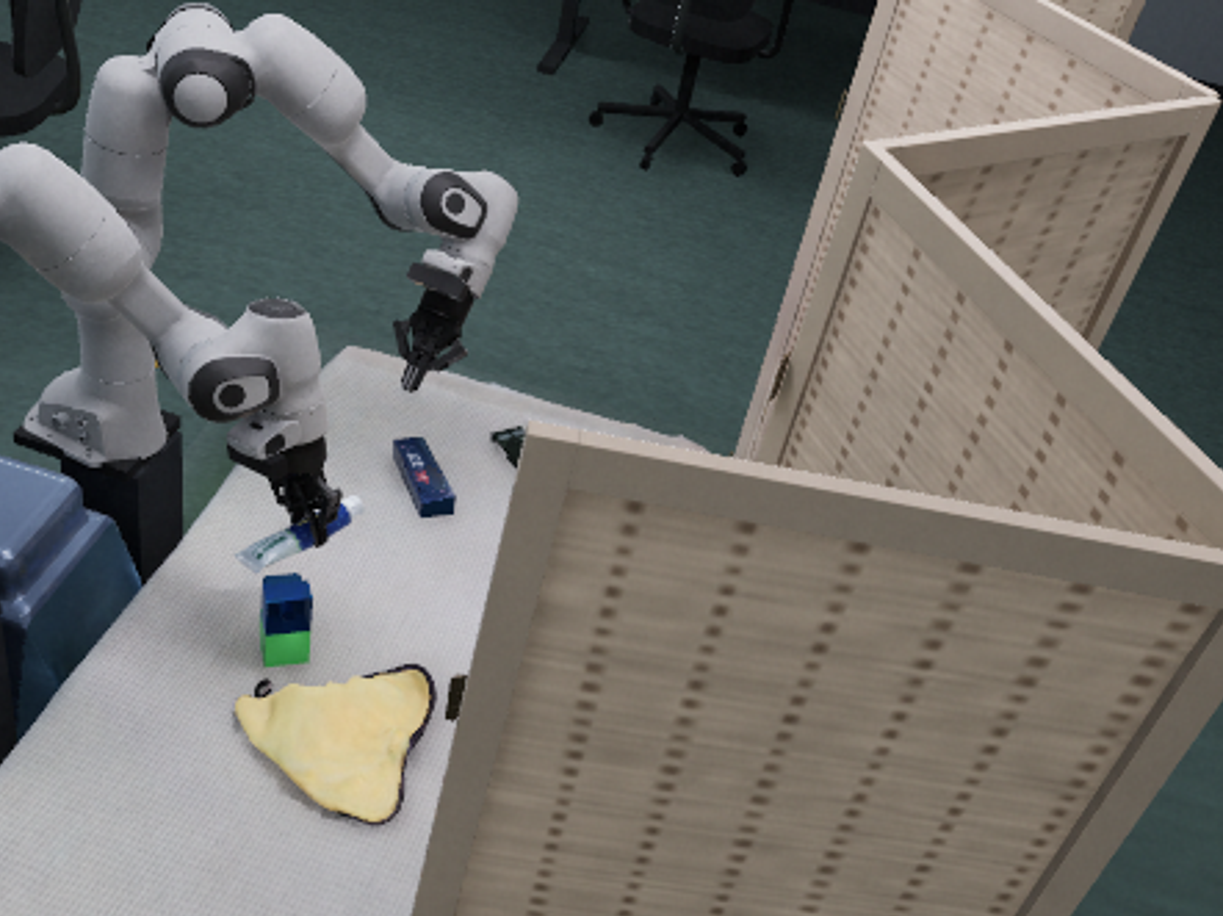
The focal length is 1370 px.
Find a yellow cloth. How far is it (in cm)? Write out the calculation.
Pixel: (355, 745)
Edge pixels: (333, 683), (346, 815)
Size in the image = sqrt((346 - 333)**2 + (815 - 683)**2) = 133 px
Real size ~ 17.5 cm
Depth = focal length * real size / size in the image = 1370 * 17.5 / 133 = 180.3 cm
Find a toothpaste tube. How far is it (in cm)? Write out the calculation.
Pixel: (286, 541)
Edge pixels: (241, 564), (311, 531)
Size in the image = sqrt((311 - 241)**2 + (564 - 531)**2) = 77 px
Real size ~ 10.3 cm
Depth = focal length * real size / size in the image = 1370 * 10.3 / 77 = 183.3 cm
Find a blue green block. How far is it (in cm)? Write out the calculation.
Pixel: (291, 593)
Edge pixels: (286, 573), (286, 633)
Size in the image = 633 - 573 = 60 px
Real size ~ 8.5 cm
Depth = focal length * real size / size in the image = 1370 * 8.5 / 60 = 194.1 cm
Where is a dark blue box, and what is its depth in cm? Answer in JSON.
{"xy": [430, 488], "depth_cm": 221.0}
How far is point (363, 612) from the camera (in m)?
2.03
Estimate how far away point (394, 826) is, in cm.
174.5
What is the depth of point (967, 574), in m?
0.82
